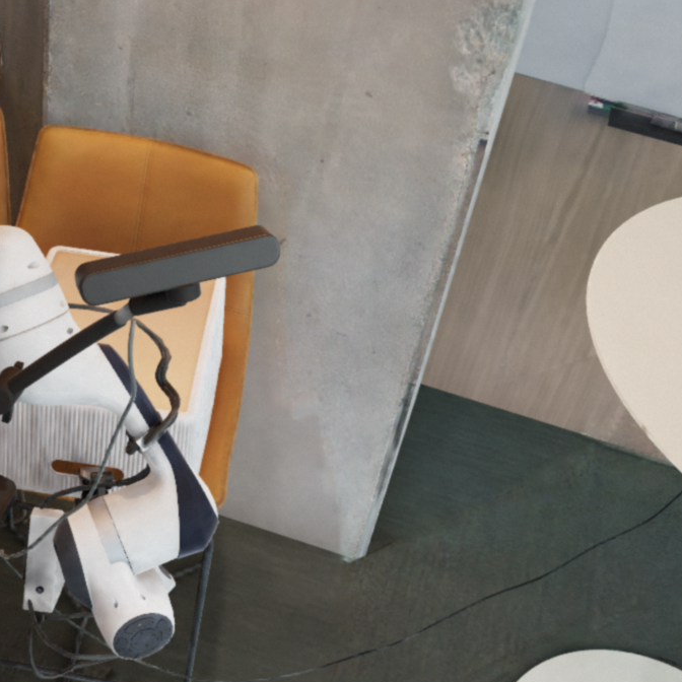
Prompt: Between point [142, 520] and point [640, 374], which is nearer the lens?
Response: point [142, 520]

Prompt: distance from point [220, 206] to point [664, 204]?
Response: 0.69 meters

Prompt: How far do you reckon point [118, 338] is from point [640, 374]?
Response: 0.70 meters

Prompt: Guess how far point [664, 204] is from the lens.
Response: 1.85 meters

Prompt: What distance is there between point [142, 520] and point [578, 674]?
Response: 1.42 meters

